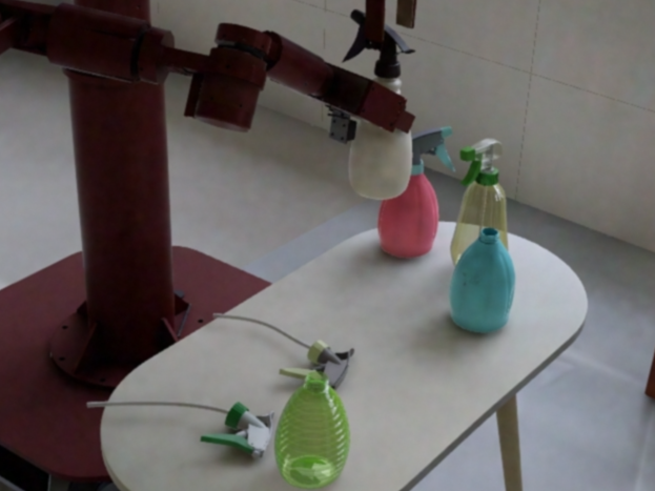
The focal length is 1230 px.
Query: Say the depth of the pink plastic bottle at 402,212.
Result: approximately 180 cm
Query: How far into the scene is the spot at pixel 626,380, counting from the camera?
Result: approximately 228 cm
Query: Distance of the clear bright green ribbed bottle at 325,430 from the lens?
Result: approximately 133 cm
